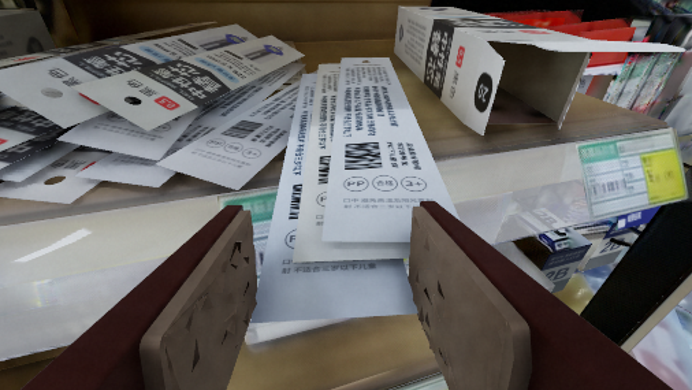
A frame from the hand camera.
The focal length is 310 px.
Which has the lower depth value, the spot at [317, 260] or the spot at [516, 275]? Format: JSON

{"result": "spot at [516, 275]"}

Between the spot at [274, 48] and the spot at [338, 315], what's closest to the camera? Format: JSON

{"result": "spot at [338, 315]"}

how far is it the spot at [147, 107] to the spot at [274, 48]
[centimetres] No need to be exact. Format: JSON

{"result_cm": 15}

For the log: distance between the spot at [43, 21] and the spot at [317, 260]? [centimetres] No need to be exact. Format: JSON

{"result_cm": 30}

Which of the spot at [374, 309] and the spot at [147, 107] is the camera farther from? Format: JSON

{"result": "spot at [147, 107]"}

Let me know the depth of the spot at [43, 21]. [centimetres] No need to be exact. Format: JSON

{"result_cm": 22}

